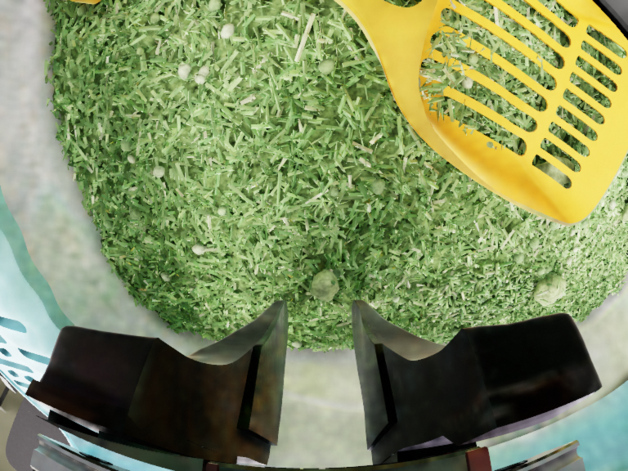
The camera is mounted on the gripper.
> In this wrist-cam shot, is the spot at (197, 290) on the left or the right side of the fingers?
left
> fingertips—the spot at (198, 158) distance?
84 mm
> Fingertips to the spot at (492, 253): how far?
96 mm
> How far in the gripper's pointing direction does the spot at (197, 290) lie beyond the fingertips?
7 mm
